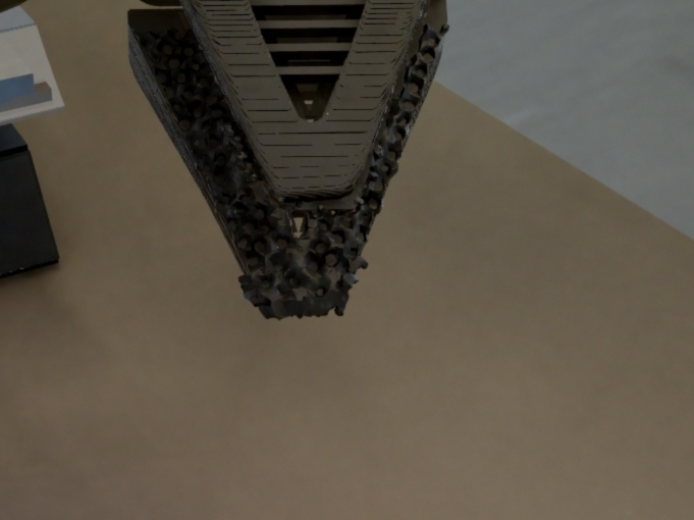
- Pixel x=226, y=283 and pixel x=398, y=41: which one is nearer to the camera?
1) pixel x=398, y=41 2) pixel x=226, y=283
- 1)
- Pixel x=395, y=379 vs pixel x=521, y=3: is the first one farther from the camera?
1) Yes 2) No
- 2)
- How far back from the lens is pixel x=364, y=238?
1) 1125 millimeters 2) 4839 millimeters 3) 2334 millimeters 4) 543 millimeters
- 4)
